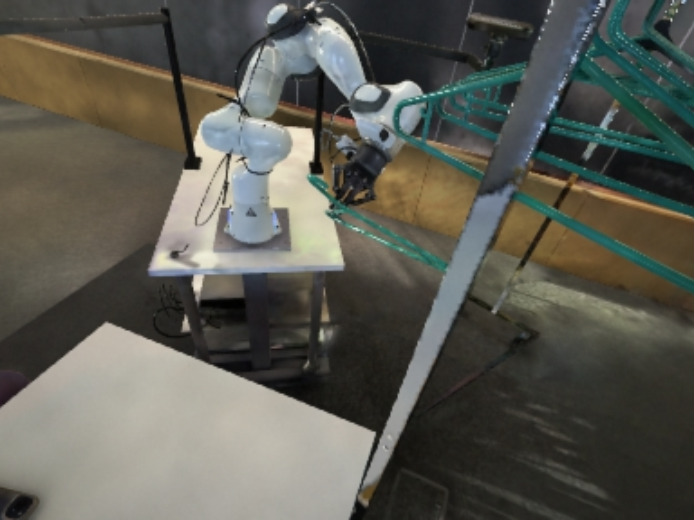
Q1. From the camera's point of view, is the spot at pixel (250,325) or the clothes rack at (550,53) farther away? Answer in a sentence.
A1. My answer is the spot at pixel (250,325).

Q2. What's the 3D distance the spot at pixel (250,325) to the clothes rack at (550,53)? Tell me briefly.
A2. 1354 mm

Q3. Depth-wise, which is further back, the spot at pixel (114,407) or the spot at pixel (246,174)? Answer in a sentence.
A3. The spot at pixel (246,174) is the farther one.

